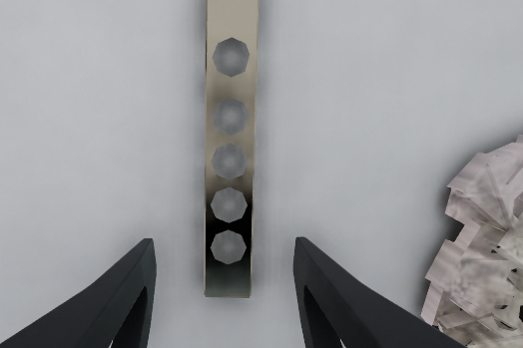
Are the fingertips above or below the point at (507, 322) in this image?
In the image, the fingertips are above the point at (507, 322).
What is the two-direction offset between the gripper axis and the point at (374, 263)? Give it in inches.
In gripper coordinates, pointing the fingers straight at the point at (374, 263) calls for a shift of 2.2 inches to the right and 0.6 inches down.
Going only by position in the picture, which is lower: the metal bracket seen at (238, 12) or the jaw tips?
The jaw tips are lower in the picture.
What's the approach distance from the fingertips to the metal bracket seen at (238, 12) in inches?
The metal bracket seen at (238, 12) is 1.3 inches ahead.
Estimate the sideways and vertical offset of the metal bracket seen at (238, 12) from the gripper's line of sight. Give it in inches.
Shift it 0.2 inches to the right and 2.7 inches up.
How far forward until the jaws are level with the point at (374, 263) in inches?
0.4 inches from the fingertips.
